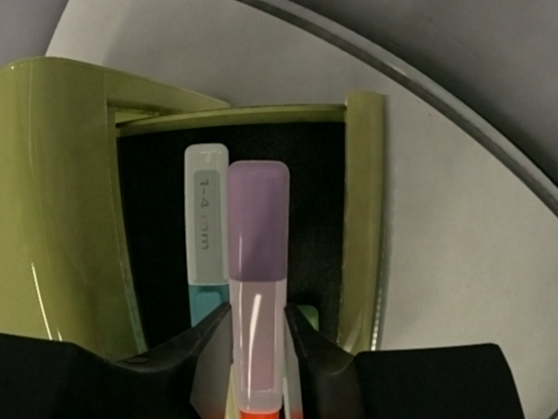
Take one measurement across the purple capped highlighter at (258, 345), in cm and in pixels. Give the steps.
Actual span ≈ 2.2 cm
Opposite edges: (233, 345), (283, 345)
Span in pixels = 283 − 233 = 50 px
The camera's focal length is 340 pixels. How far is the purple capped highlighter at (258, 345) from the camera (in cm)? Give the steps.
Depth = focal length × actual span ÷ span in pixels = 340 × 2.2 ÷ 50 = 15.0 cm
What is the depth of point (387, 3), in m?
0.197
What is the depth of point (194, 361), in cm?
8.0
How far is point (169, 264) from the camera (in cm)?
20.5
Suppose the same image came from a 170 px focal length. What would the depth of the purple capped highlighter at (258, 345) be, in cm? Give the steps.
Depth = focal length × actual span ÷ span in pixels = 170 × 2.2 ÷ 50 = 7.5 cm
